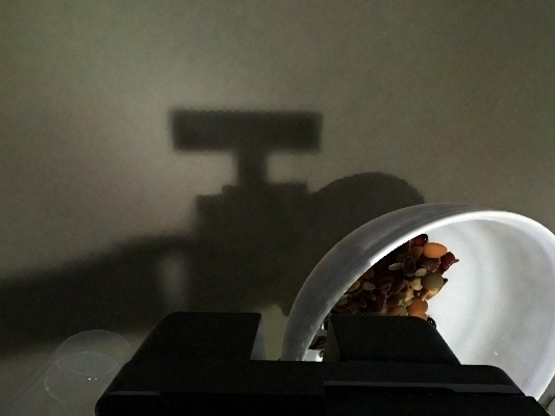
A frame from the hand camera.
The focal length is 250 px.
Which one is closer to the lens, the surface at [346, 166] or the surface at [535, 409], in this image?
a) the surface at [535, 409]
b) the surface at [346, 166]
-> a
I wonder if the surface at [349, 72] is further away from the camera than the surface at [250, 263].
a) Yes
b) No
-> b
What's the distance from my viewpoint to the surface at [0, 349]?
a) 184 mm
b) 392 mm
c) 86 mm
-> a
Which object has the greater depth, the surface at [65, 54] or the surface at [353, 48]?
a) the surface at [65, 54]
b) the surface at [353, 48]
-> b
